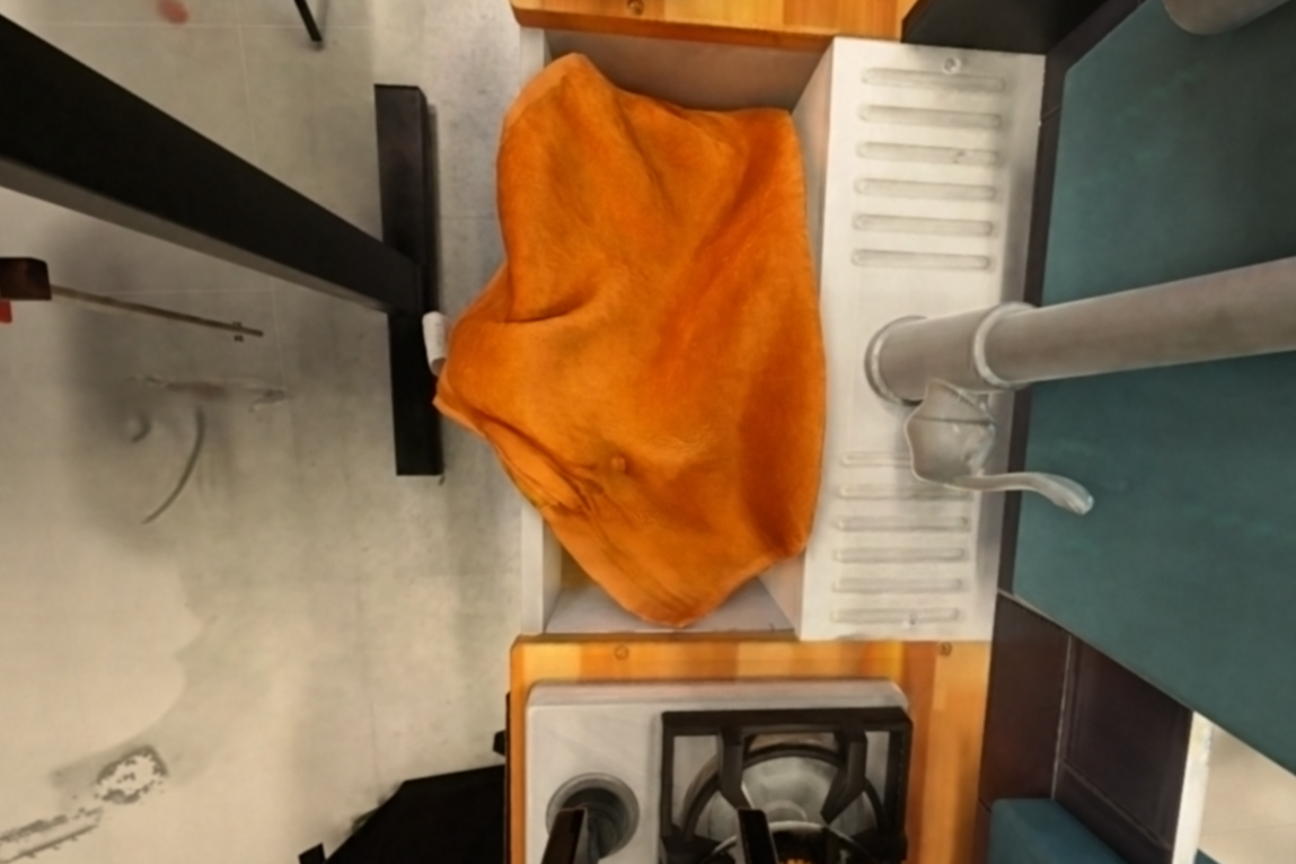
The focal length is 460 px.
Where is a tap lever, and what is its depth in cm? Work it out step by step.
Location: (1059, 486)
Edges: (976, 476), (1093, 500)
Apparent size = √((1093 − 976)² + (500 − 476)²) = 119 px
True size ≈ 4.3 cm
Distance from the camera = focal length × true size ÷ apparent size = 460 × 4.3 ÷ 119 = 16.6 cm
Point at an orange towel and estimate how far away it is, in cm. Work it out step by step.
Location: (664, 450)
Edges: (579, 563), (703, 111)
Apparent size = √((703 − 579)² + (563 − 111)²) = 469 px
True size ≈ 28.0 cm
Distance from the camera = focal length × true size ÷ apparent size = 460 × 28.0 ÷ 469 = 27.5 cm
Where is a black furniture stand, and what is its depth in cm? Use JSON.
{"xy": [1, 117], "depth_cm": 25.8}
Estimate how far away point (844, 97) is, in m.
0.239
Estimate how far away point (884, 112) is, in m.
0.243
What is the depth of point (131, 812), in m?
0.822
